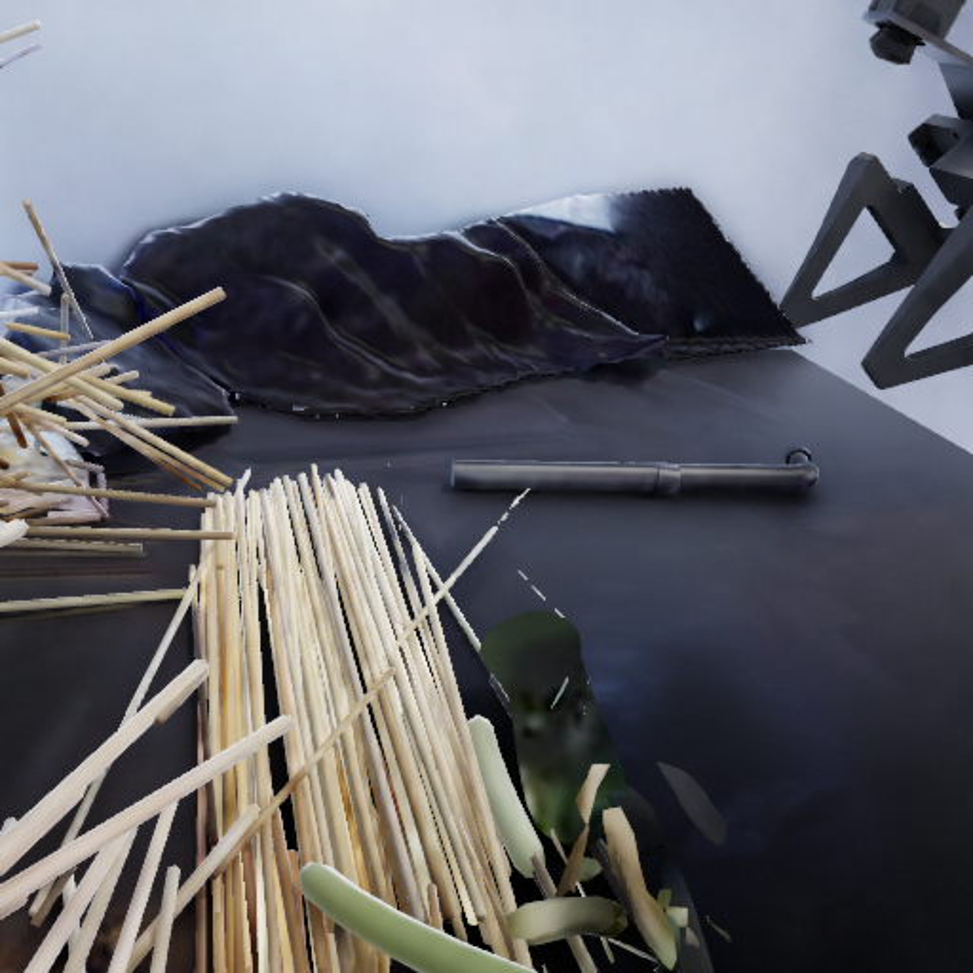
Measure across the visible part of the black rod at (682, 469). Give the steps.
Real span ≈ 16.5 cm
Endpoints: (452, 473), (816, 468)
Span in the image = √((816 − 452)² + (473 − 468)²) = 364 px
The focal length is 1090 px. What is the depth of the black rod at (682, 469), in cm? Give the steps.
Distance from the camera = focal length × real span / span in the image = 1090 × 16.5 / 364 = 49.4 cm
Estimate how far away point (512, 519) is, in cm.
45.4
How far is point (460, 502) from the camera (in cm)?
46.6
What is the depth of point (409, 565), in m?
0.411
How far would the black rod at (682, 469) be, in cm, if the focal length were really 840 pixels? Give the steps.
Distance from the camera = focal length × real span / span in the image = 840 × 16.5 / 364 = 38.1 cm
